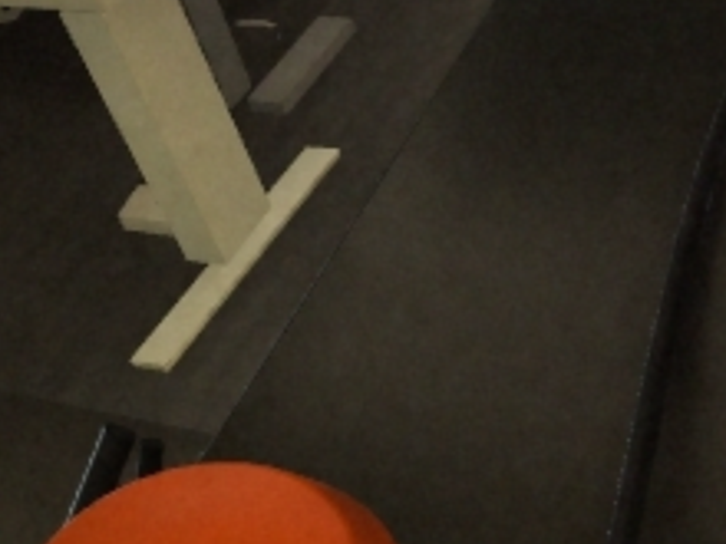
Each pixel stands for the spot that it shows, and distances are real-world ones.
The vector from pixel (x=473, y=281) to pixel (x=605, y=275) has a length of 33 mm.
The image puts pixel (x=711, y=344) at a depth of 321 mm.
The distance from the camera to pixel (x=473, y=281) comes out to 361 mm.
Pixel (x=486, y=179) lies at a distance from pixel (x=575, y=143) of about 26 mm.
